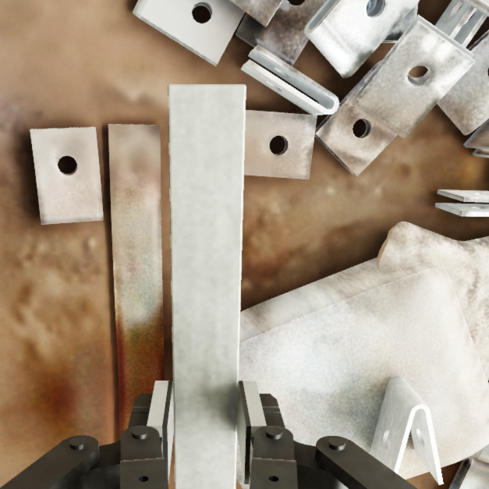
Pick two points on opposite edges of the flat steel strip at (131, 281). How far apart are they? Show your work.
True size ≈ 2.4 cm
Opposite edges: (113, 281), (162, 281)
Size in the image = 162 - 113 = 49 px
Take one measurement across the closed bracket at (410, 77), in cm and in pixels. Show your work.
True size ≈ 3.0 cm
Opposite edges: (384, 57), (439, 100)
Size in the image = √((439 - 384)² + (100 - 57)²) = 70 px
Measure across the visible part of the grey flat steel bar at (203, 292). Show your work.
True size ≈ 2.5 cm
Opposite edges: (171, 292), (240, 292)
Size in the image = 240 - 171 = 69 px
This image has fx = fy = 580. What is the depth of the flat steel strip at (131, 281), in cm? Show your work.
Depth = focal length × true size / size in the image = 580 × 2.4 / 49 = 28.4 cm
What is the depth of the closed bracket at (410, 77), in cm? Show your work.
Depth = focal length × true size / size in the image = 580 × 3.0 / 70 = 24.9 cm
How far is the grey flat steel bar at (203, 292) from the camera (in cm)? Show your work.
Depth = focal length × true size / size in the image = 580 × 2.5 / 69 = 21.0 cm
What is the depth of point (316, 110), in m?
0.250
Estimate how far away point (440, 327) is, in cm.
26.3
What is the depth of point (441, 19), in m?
0.258
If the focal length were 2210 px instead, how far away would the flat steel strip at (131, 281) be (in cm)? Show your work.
Depth = focal length × true size / size in the image = 2210 × 2.4 / 49 = 108.2 cm
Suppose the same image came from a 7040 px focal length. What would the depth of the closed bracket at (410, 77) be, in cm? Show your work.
Depth = focal length × true size / size in the image = 7040 × 3.0 / 70 = 301.7 cm
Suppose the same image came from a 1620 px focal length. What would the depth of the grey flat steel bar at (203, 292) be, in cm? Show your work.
Depth = focal length × true size / size in the image = 1620 × 2.5 / 69 = 58.7 cm
